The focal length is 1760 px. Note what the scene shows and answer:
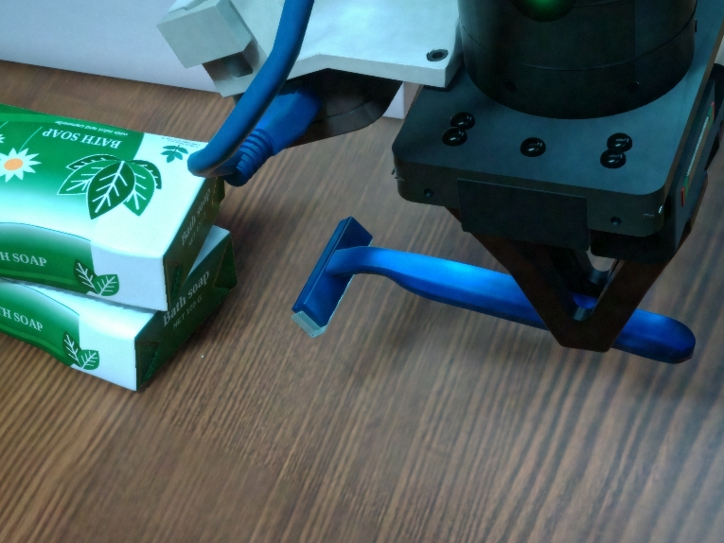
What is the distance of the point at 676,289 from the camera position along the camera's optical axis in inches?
22.78

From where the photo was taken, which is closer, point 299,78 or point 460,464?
point 299,78

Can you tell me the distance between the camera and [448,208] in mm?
457

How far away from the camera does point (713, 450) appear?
1.740 ft

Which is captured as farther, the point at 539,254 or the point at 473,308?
the point at 473,308

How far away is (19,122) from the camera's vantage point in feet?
1.862

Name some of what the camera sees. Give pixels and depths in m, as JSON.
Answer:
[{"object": "blue razor", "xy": [506, 302], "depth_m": 0.502}]

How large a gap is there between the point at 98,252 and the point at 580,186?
0.185m

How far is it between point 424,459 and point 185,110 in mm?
189

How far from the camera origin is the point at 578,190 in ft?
1.314

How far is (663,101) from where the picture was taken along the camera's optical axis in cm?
41.9

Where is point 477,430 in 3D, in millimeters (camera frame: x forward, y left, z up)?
(540, -35, -49)

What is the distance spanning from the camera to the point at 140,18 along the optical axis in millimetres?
646

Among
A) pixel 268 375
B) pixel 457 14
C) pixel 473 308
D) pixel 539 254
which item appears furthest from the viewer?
pixel 268 375

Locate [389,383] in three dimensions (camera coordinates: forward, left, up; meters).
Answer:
(0.556, -0.009, -0.035)

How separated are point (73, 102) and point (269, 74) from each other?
1.017ft

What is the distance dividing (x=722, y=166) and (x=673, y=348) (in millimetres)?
148

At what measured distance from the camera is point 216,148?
0.388m
